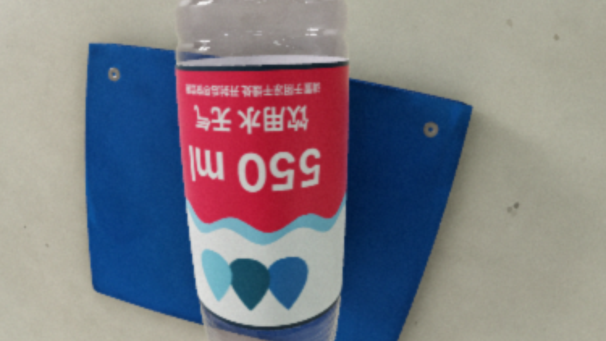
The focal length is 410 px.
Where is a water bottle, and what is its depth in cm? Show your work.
Location: (290, 238)
Opposite edges: (184, 182), (347, 179)
Size in pixels = √((347 − 184)² + (182 − 179)²) = 163 px
True size ≈ 5.7 cm
Depth = focal length × true size ÷ size in pixels = 410 × 5.7 ÷ 163 = 14.3 cm
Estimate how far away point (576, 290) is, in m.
0.205
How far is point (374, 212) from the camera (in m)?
0.191
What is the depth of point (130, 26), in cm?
20.3
